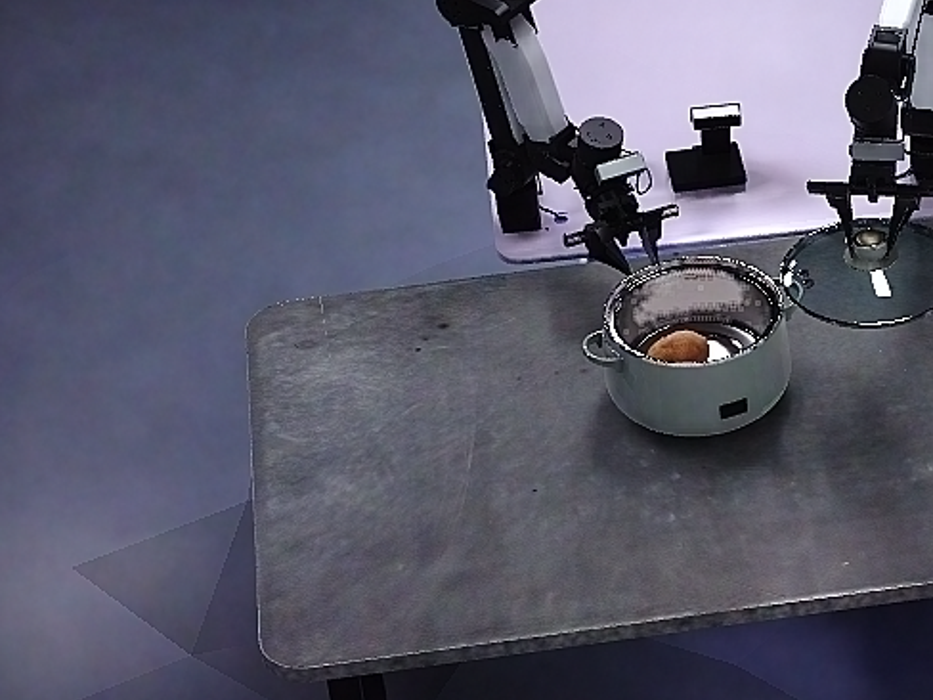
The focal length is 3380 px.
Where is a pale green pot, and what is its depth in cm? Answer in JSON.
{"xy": [746, 316], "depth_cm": 452.6}
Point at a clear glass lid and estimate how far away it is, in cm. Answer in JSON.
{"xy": [930, 264], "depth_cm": 435.1}
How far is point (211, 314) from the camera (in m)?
5.995
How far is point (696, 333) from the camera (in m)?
4.452
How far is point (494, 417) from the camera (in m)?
4.495
